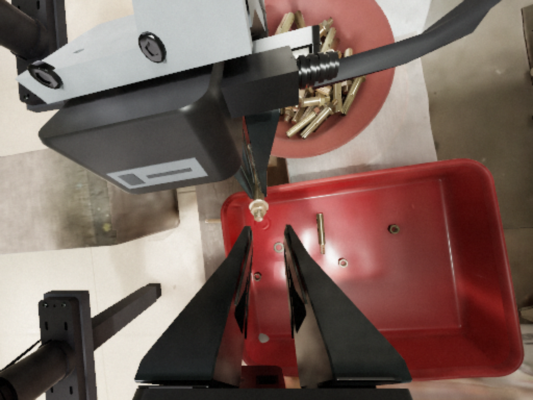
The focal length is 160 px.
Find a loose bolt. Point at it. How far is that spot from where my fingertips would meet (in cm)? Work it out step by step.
Where the fingertips would meet: at (268, 234), depth ≈ 11.9 cm
Loose bolt: at (321, 232), depth ≈ 23.6 cm
Ahead = object depth - fingertip depth = 23.6 - 11.9 = 11.7 cm
Right of the fingertips ≈ 7.7 cm
Down from the fingertips ≈ 2.3 cm
Straight-line distance = √(ahead² + right² + down²) = √(11.7² + 7.7² + 2.3²) = 14.2 cm
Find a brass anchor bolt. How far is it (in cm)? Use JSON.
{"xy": [302, 125], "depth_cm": 22.7}
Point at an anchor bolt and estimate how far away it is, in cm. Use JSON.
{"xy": [345, 109], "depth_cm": 21.6}
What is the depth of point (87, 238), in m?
0.299
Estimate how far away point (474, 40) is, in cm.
30.7
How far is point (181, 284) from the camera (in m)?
0.478
